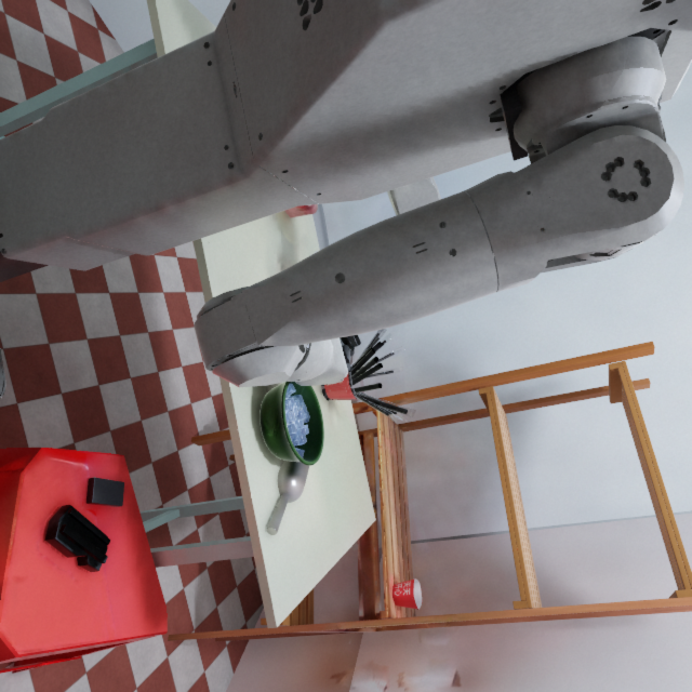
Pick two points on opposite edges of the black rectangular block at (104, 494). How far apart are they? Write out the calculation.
True size ≈ 4.6 cm
Edge pixels: (104, 505), (106, 479)
Apparent size = √((106 − 104)² + (505 − 479)²) = 26 px
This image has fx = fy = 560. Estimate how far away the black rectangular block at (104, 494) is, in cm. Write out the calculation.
Depth = focal length × true size ÷ apparent size = 560 × 4.6 ÷ 26 = 99.1 cm
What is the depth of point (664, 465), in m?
1.993
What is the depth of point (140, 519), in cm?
108.5
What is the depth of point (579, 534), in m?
2.046
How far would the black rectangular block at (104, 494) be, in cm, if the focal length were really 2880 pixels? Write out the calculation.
Depth = focal length × true size ÷ apparent size = 2880 × 4.6 ÷ 26 = 509.5 cm
